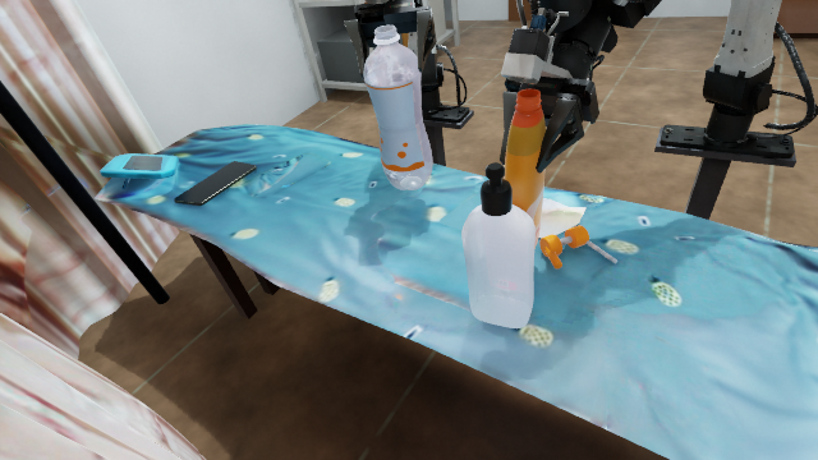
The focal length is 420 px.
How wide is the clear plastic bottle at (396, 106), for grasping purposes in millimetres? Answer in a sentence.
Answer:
The true width of the clear plastic bottle at (396, 106) is 73 millimeters.
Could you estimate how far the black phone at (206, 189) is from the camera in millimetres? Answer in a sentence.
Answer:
The distance between the lens and the black phone at (206, 189) is 929 millimeters.
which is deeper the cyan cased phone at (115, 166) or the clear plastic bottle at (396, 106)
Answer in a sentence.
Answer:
Depth comparison of the cyan cased phone at (115, 166) and the clear plastic bottle at (396, 106): the farther is the cyan cased phone.
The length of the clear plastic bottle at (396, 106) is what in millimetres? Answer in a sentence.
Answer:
At its longest, the clear plastic bottle at (396, 106) measures roughly 262 millimeters.
